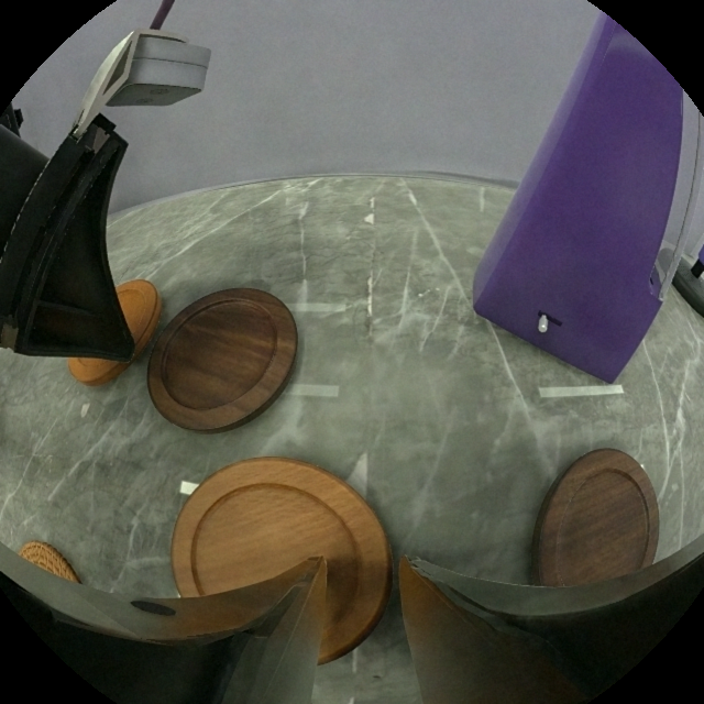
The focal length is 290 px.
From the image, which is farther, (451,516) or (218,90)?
(218,90)

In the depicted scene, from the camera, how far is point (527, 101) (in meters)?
0.196

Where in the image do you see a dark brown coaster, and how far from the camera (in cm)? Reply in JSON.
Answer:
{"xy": [233, 367], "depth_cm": 13.8}

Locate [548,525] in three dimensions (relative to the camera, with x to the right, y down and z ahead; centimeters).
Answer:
(8.3, 7.3, 8.8)

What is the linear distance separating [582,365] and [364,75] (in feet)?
1.069

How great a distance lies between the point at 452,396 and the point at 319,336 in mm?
75

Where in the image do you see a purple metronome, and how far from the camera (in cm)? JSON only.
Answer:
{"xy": [582, 209], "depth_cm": 8.5}

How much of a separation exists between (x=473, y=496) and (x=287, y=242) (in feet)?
0.657

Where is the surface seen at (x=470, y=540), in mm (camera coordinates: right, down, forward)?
(48, 77, 95)

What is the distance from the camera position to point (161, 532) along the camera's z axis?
96 millimetres

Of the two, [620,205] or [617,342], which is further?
[617,342]

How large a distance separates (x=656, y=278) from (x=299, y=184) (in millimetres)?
309

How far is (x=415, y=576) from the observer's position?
61 millimetres

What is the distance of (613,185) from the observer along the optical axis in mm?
70

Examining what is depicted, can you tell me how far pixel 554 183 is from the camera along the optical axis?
8.6 cm

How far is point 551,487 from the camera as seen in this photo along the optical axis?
10.0 centimetres

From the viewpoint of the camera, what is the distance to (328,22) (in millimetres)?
153

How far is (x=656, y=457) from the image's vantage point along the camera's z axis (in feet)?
0.326

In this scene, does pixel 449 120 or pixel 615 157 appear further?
pixel 449 120
